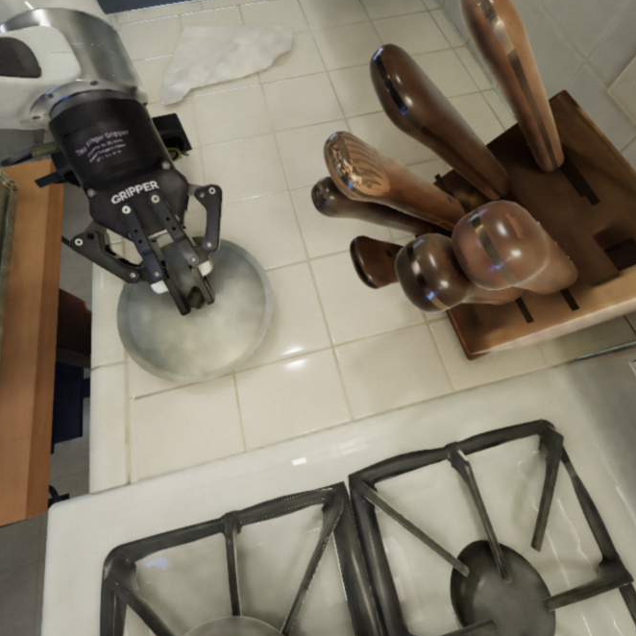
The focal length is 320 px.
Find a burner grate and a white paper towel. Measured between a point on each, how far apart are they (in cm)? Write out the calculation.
Burner grate: pixel (335, 511), depth ≈ 28.9 cm
White paper towel: pixel (213, 53), depth ≈ 53.4 cm
Offset across the image ≈ 62.6 cm
Depth offset = 53.4 - 28.9 = 24.5 cm
Total distance = √(offset across the image² + depth offset²) = √(62.6² + 24.5²) = 67.2 cm
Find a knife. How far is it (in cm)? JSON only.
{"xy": [430, 127], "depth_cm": 11.4}
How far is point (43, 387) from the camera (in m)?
0.48
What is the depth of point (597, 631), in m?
0.29
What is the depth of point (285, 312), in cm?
37.5
